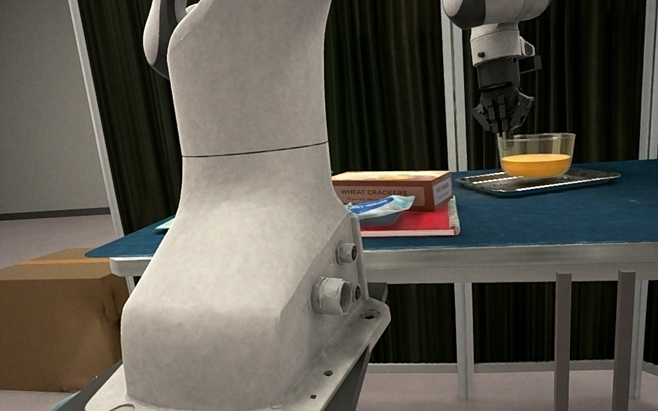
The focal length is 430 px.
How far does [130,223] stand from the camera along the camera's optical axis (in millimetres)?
1322

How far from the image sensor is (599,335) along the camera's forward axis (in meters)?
1.24

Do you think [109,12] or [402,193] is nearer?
[402,193]

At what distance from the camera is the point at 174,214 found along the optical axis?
4.282 ft

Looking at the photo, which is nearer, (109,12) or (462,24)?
(462,24)

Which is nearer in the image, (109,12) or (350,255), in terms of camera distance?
(350,255)

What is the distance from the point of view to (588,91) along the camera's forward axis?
111.0 centimetres

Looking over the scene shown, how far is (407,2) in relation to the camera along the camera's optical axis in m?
1.11

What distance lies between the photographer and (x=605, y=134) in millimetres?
1128

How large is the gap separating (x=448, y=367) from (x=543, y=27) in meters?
0.99

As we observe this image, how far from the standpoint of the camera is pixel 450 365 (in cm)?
130.4

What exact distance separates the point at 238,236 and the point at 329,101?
3.235ft

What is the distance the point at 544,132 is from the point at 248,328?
3.733ft

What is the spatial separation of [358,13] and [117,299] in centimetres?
121.3

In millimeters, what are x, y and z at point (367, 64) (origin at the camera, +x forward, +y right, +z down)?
(1158, 104, -383)

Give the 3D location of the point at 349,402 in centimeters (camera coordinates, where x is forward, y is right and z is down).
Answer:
(23.2, 1.1, 10.7)

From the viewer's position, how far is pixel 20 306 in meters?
1.50
